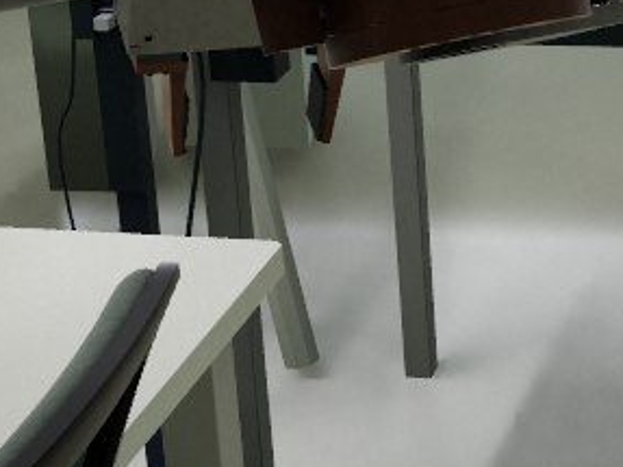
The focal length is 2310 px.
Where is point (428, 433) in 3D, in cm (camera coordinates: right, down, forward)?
(16.1, 27.3, 316.6)

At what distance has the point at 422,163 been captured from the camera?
3.226 meters

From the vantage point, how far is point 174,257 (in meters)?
1.853

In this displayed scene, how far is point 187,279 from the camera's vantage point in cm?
180.9

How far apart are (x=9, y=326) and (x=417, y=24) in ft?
3.639

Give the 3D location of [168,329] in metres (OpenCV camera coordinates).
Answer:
(-0.106, 0.071, 1.722)

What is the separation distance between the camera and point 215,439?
1854 mm

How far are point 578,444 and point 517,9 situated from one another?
2.467 metres

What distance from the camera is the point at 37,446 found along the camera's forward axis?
1081mm

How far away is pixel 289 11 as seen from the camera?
2.292 feet

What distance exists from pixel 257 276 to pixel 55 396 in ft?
2.204

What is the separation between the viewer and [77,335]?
5.656ft

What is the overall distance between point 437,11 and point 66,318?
1110 millimetres

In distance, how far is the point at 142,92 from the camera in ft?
7.842

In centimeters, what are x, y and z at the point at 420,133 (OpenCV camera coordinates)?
(15.1, -13.9, 320.8)

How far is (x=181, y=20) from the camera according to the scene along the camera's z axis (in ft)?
3.815
